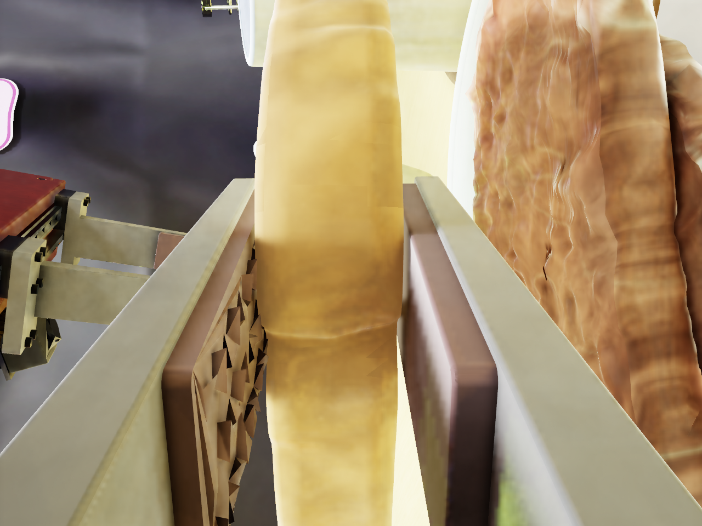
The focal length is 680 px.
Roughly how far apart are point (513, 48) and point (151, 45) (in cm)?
109.8

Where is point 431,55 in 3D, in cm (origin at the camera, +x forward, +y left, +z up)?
(26.2, -3.1, 8.0)

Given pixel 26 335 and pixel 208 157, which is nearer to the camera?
pixel 26 335

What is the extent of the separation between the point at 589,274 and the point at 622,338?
13mm

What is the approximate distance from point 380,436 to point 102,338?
0.045 meters

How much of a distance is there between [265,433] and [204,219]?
607 millimetres

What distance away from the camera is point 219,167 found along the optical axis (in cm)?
90.9

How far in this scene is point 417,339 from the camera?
0.216ft

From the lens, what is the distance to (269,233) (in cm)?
7.1

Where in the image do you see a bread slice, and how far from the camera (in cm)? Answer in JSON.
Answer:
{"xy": [310, 264], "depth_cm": 7.2}

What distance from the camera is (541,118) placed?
0.432 feet

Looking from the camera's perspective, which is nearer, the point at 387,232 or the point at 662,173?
the point at 387,232

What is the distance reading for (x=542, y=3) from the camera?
0.430 feet

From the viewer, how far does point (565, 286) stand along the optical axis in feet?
0.423

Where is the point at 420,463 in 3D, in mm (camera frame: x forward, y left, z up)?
(64, -7, -19)

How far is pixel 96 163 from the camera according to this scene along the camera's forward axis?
89.1 cm

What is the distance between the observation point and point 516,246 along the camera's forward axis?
5.73 inches

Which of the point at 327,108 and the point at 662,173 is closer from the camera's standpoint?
the point at 327,108
